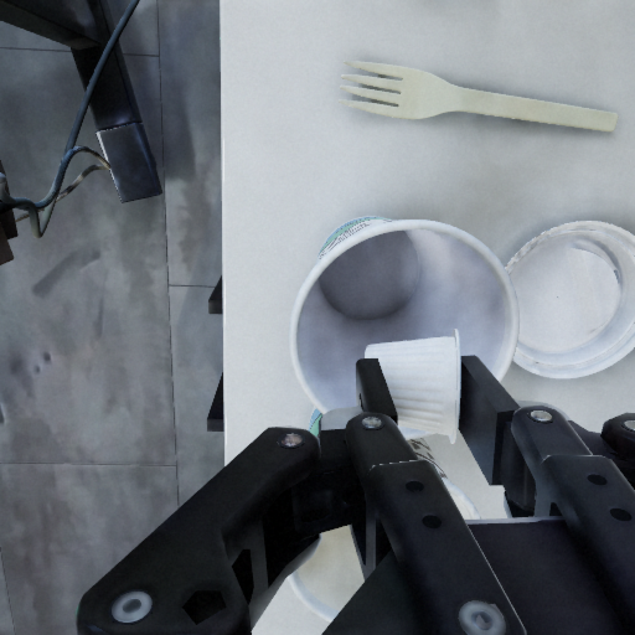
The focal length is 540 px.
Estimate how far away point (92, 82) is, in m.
0.642
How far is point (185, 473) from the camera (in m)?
1.350
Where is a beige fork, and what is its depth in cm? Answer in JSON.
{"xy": [429, 91], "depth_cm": 28.0}
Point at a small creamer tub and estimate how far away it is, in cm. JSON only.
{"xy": [435, 370], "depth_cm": 15.9}
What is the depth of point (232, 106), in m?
0.283
